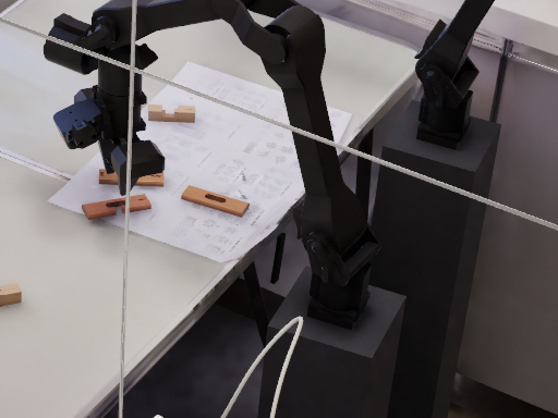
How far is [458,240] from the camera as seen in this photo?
2891 millimetres

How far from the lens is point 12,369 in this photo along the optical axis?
2.381 meters

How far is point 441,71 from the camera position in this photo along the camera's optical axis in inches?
109.58

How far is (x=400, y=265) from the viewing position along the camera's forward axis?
9.693ft

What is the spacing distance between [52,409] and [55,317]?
0.173 m

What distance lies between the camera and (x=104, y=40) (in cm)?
247.2

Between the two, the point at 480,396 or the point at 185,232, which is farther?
the point at 480,396

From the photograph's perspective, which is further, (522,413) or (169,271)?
(522,413)

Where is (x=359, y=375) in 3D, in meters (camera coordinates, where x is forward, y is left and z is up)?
(2.483, -0.101, -0.209)

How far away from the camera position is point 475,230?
297.9cm

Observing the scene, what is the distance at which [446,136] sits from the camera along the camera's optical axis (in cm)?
285.1

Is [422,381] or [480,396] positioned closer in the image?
[422,381]

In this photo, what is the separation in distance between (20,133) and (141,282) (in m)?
0.374

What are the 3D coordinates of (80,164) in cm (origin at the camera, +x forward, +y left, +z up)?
(274.2, 27.6, 6.1)

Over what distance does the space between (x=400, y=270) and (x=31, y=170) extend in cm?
59.4

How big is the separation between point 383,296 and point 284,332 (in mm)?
154

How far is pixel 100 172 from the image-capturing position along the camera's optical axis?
2.712 metres

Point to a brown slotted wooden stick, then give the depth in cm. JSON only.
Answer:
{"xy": [101, 207], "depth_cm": 264.6}
